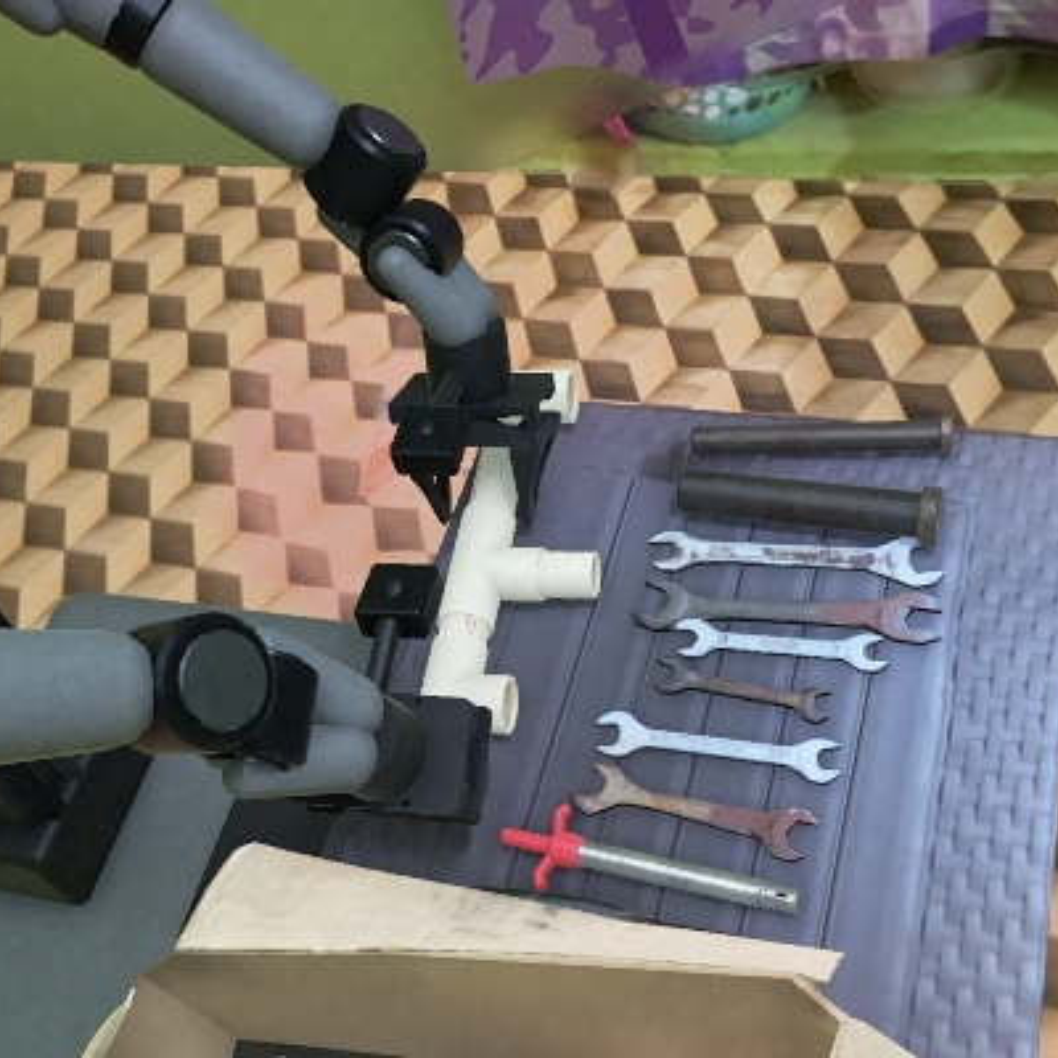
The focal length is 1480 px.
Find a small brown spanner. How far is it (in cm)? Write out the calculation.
Location: (696, 681)
Endpoints: (673, 677), (814, 704)
Apparent span = sqrt((814 - 673)**2 + (704 - 677)**2) = 144 px
Real span ~ 9.0 cm
Distance = focal length * real span / apparent span = 1480 * 9.0 / 144 = 92.5 cm
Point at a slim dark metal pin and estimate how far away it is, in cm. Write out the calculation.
Location: (847, 432)
Endpoints: (690, 437), (952, 433)
Apparent span = sqrt((952 - 690)**2 + (437 - 433)**2) = 262 px
Real span ~ 17.6 cm
Distance = focal length * real span / apparent span = 1480 * 17.6 / 262 = 99.4 cm
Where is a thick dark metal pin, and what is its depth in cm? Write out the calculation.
Location: (710, 490)
Endpoints: (677, 497), (943, 517)
Apparent span = sqrt((943 - 677)**2 + (517 - 497)**2) = 267 px
Real span ~ 17.5 cm
Distance = focal length * real span / apparent span = 1480 * 17.5 / 267 = 97.0 cm
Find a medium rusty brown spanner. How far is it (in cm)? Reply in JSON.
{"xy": [622, 794], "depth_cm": 89.5}
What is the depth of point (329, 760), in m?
0.751
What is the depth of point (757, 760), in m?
0.890
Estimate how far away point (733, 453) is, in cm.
103.5
